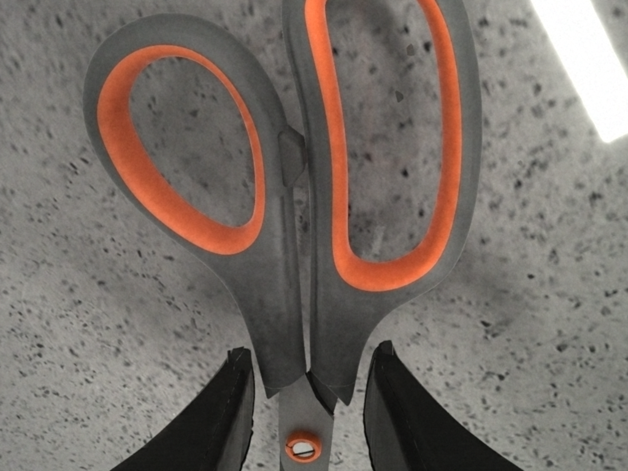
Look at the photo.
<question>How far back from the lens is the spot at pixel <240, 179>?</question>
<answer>I'd estimate 15.0cm.</answer>
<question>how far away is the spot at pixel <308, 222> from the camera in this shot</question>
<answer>15.3cm from the camera.</answer>
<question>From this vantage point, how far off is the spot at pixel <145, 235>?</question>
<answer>Close to 16.5cm.</answer>
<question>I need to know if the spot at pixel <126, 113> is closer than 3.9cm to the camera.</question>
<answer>no</answer>
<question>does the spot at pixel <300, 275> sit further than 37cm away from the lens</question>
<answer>no</answer>
